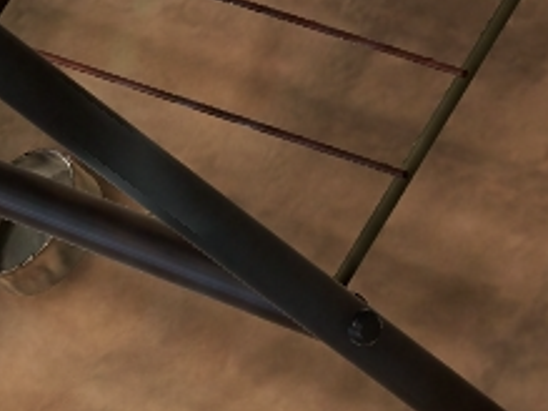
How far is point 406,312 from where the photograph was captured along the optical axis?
1685 mm

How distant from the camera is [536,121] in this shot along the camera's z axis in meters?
1.690

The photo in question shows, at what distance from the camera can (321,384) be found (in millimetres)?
1693

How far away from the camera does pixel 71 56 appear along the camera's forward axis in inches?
72.99

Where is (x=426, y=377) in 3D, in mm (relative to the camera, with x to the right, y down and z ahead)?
(38, 42, 1482)

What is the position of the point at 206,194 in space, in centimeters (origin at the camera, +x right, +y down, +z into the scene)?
(-1.6, -0.3, 142.9)

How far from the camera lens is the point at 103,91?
1.833m

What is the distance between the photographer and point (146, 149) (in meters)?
1.415

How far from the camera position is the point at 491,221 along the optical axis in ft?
5.514

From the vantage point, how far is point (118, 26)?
6.055 feet

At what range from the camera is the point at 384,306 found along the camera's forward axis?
1.692 meters
